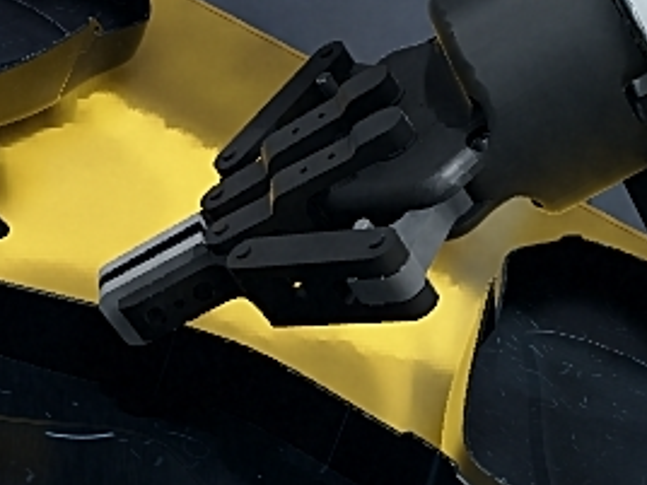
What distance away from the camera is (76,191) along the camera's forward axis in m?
0.892

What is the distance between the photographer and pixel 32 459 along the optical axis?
0.552 metres

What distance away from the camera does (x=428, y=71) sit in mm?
568

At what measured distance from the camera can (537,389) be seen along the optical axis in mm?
883

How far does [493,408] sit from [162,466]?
1.006ft

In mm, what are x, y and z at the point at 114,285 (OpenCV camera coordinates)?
(-61, 13, 569)

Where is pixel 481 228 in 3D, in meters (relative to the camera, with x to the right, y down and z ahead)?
(0.085, -0.008, 1.039)

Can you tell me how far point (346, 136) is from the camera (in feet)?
1.852

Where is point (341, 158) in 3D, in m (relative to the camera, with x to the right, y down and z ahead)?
(0.005, -0.024, 0.544)

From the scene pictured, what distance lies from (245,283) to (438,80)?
0.270 feet

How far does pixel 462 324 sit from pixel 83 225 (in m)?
0.189

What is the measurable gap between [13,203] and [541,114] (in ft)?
1.278

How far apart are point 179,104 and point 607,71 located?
53.6 cm

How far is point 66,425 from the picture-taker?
0.568 metres

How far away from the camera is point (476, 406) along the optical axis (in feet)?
2.773

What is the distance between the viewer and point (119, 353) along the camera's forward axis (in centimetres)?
58.9

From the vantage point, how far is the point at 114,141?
95.8 centimetres

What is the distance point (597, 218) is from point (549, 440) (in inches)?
11.74
